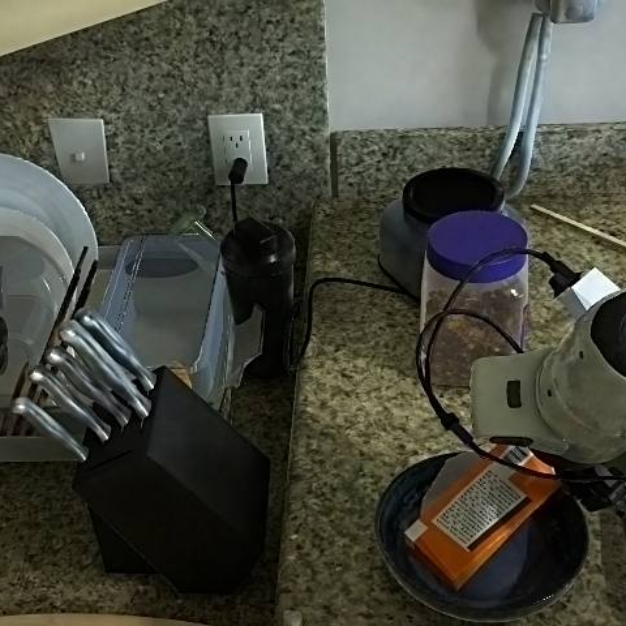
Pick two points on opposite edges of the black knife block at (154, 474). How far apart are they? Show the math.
Real span: about 20.5 cm
Endpoints: (87, 457), (267, 503)
Span in pixels = sqrt((267 - 87)^2 + (503 - 457)^2) = 186 px
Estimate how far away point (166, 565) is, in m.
1.189
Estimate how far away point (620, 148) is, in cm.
149.2
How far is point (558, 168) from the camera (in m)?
1.523
